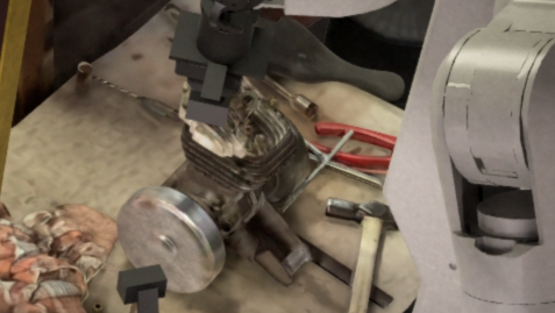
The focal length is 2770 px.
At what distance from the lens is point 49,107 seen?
3.240 m

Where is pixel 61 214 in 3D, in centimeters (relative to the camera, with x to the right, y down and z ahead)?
(-24.3, 6.5, 311.1)

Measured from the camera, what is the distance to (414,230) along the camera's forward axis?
2462mm

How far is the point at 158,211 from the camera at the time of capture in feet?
9.834

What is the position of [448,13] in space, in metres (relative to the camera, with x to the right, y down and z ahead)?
(0.141, -0.118, 2.291)

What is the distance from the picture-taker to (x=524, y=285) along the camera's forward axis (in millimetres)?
2109

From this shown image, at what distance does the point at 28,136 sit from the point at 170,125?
0.170m

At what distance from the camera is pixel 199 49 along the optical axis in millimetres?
2882

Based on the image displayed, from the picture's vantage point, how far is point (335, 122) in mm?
3301

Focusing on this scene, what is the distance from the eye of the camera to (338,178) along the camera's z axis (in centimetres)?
323.8

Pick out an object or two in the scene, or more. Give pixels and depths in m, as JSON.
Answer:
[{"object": "wooden handled hammer", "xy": [374, 222], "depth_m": 3.170}, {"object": "dark grey guard plate", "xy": [289, 59], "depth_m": 3.319}, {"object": "small metal engine", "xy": [270, 157], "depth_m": 2.988}]

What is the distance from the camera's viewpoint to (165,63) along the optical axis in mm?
3323
